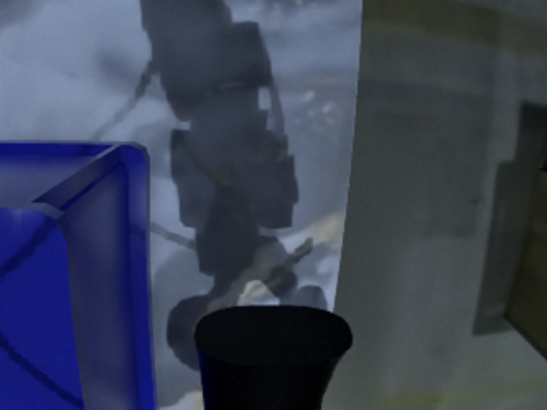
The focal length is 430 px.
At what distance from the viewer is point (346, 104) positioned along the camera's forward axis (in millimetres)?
363

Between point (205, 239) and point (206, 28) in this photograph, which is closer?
point (206, 28)

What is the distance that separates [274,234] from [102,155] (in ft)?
0.551

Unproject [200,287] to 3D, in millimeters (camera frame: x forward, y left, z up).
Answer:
(399, 69, -78)

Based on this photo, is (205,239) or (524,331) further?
(524,331)

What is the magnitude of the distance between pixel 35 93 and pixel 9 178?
0.127m

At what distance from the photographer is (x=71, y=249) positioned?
18.1cm

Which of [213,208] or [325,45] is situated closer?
[325,45]

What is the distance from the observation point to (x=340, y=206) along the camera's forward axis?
38.5 centimetres

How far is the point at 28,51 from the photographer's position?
0.336 m

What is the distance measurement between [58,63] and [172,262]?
21.3 cm

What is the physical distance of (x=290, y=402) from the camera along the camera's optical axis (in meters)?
0.122

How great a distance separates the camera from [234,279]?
0.399 meters

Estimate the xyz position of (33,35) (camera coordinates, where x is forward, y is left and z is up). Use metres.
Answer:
(0.332, 0.218, 0.156)

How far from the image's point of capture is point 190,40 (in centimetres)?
34.3

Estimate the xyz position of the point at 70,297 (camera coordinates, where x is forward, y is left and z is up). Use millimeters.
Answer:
(180, 93, -43)

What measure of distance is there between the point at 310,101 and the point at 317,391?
0.278 metres

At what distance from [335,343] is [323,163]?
261 mm

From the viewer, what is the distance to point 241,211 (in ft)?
1.255

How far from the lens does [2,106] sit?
346 millimetres

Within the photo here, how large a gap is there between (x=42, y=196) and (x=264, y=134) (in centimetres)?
21.2
